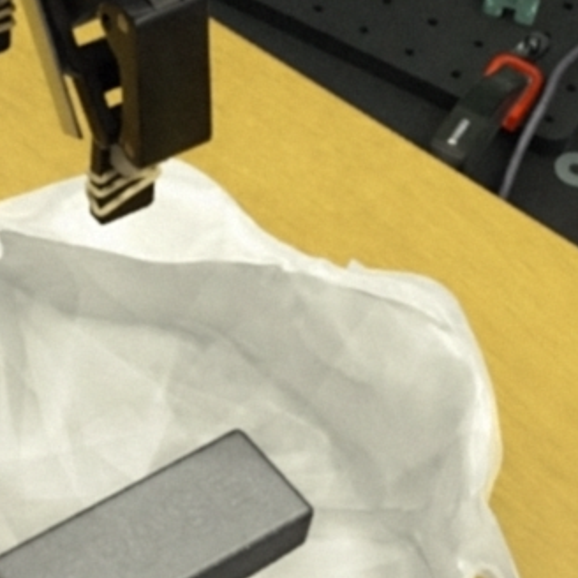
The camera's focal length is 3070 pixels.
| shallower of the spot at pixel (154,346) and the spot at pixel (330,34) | The spot at pixel (154,346) |
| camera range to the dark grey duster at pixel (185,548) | 1.2 metres |
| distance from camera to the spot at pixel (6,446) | 1.2 metres |
